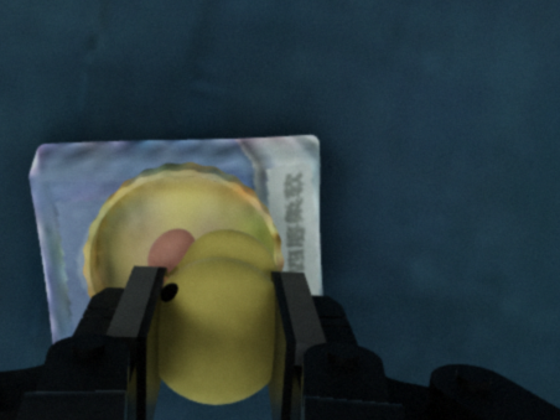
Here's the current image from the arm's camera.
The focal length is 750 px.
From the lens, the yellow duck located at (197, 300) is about one hundred thirty-seven millimetres away.
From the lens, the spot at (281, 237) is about one hundred eighty-nine millimetres away.
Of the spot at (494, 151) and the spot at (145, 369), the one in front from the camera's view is the spot at (145, 369).
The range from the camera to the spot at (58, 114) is one hundred ninety-nine millimetres.
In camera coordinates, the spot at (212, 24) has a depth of one hundred ninety-six millimetres.
